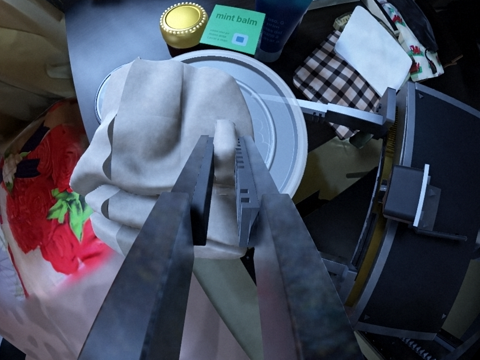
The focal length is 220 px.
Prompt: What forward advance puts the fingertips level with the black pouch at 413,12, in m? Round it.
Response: 0.19 m

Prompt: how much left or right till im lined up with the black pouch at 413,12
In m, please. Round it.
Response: right: 0.31 m

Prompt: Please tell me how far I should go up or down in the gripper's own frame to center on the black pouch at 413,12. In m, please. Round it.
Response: up: 0.19 m

